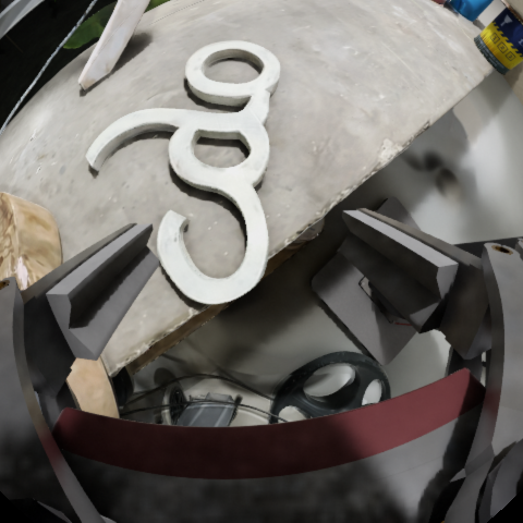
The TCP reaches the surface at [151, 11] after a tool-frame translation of 13.6 centimeters left, 28.1 centimeters up and 21.5 centimeters forward.
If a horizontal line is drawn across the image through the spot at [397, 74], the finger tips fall below it.
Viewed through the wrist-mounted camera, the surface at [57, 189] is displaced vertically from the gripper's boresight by 2.3 centimeters up.
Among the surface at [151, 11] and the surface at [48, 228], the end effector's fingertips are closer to the surface at [48, 228].
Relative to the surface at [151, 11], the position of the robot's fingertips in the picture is lower.
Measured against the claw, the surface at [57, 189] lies left.
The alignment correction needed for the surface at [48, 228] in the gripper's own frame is 18.9 centimeters left and 1.1 centimeters down.
